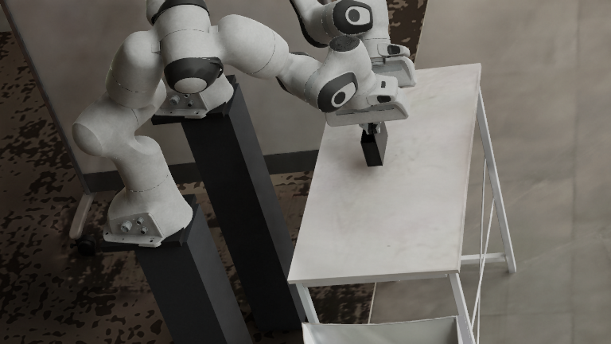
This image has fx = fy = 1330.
- I want the one farther from the camera, the spot at (x=356, y=281) or the spot at (x=92, y=253).
- the spot at (x=92, y=253)
- camera to the spot at (x=18, y=29) distance pls
- 4.24 m
- What's the camera's distance to the spot at (x=231, y=101)?
- 3.58 m
- Out of the spot at (x=94, y=276) and the spot at (x=473, y=78), which is closer in?
- the spot at (x=473, y=78)
